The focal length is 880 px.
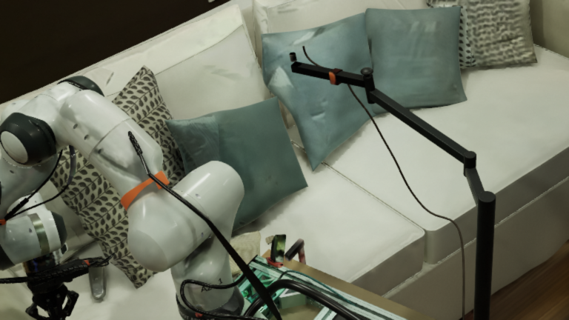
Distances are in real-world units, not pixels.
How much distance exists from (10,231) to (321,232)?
2.867 ft

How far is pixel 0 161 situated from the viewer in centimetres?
178.1

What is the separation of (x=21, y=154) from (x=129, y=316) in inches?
32.16

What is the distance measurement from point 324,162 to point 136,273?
0.702 metres

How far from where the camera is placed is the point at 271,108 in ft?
8.368

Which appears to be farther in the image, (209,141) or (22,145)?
(209,141)

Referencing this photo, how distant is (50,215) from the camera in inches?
76.26

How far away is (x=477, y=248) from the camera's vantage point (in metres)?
1.642

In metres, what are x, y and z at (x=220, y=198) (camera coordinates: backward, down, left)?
(-1.562, 0.069, 0.114)

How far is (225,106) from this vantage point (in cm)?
272.1

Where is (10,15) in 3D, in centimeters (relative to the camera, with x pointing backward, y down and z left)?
(-362.2, -59.8, 113.0)

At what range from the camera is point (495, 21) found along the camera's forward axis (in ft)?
9.666

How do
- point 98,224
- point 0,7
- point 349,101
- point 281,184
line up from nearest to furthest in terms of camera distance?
point 98,224, point 281,184, point 349,101, point 0,7

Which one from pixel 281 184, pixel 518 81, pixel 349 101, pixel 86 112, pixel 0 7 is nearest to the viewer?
pixel 86 112

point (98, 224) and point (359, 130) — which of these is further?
point (359, 130)

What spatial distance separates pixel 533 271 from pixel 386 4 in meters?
1.018

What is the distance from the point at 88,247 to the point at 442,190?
1.033m

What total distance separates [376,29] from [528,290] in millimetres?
982

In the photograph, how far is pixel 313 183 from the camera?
262.5 cm

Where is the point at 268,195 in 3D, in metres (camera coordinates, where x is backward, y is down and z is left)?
(-2.452, 0.100, 0.045)

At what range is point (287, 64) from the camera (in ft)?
8.683

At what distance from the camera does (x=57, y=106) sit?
1.610m
